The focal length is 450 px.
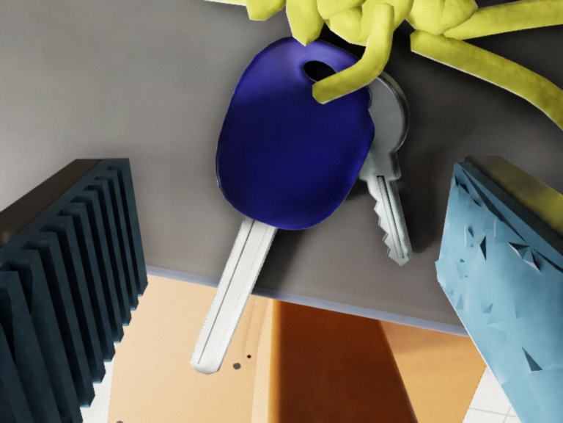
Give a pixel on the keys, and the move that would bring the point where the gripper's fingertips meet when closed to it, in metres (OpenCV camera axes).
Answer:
(286, 183), offset (0.000, -0.007, 0.007)

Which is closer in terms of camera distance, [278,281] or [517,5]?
[517,5]

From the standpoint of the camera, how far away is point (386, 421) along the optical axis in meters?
0.390

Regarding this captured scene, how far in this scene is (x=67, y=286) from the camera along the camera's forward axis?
0.051 m

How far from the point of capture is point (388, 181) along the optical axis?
86 millimetres

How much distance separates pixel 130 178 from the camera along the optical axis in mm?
73

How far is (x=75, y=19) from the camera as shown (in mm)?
84

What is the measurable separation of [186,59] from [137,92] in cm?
1.2

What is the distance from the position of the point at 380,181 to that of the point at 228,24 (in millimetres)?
41

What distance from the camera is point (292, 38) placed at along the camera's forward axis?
7.6 centimetres

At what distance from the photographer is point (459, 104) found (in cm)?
8.8

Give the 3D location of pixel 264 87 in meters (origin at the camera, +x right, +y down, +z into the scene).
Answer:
(-0.003, -0.022, 0.079)

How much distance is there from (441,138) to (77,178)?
67mm

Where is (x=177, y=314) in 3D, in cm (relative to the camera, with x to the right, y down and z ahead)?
(-15.4, 15.2, 66.4)

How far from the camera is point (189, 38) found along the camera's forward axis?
0.085 meters

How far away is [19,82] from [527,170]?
0.337ft

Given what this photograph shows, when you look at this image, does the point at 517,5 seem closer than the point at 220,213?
Yes

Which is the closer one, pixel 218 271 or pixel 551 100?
pixel 551 100
